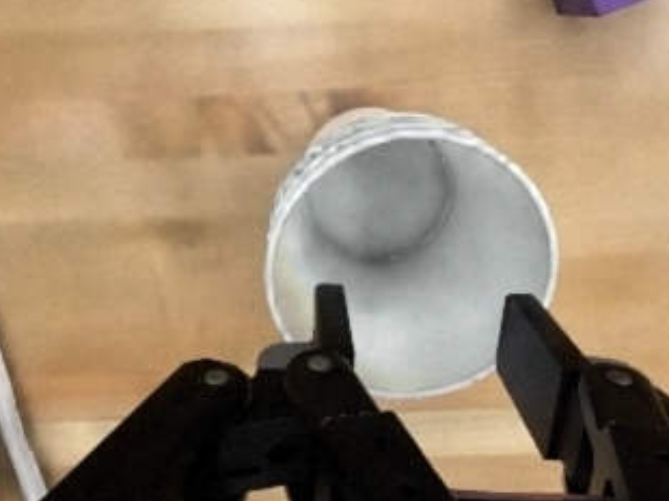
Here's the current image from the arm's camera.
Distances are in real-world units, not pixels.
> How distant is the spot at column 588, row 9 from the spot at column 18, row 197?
approx. 24.2 centimeters
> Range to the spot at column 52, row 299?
approx. 30.7 centimeters
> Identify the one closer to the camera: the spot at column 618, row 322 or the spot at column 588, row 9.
the spot at column 588, row 9
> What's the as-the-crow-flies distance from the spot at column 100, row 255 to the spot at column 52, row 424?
approx. 9.5 centimeters
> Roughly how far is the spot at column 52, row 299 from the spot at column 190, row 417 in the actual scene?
approx. 23.0 centimeters
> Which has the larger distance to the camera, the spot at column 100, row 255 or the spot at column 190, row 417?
the spot at column 100, row 255
